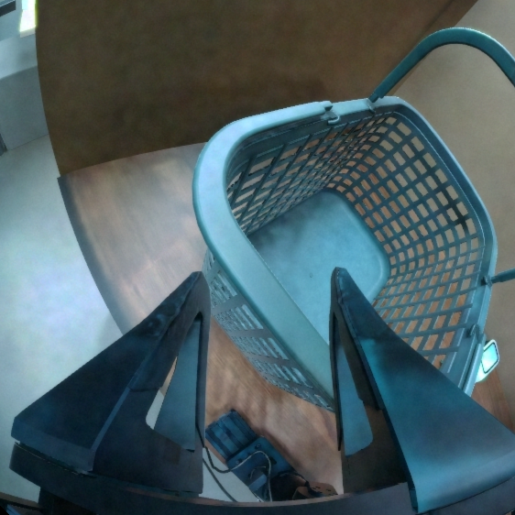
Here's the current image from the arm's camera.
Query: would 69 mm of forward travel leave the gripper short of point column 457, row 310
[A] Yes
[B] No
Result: [A]
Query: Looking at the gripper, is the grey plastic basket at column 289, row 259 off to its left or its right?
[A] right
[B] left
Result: [A]
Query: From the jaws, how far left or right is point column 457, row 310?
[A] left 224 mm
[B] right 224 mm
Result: [B]
